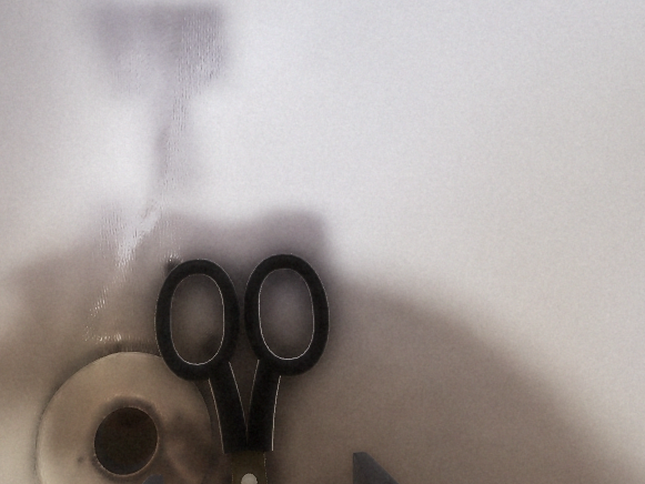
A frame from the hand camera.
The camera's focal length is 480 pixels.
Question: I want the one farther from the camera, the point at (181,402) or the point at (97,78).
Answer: the point at (181,402)

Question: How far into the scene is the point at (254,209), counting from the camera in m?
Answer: around 0.184 meters

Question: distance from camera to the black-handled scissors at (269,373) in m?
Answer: around 0.165 meters

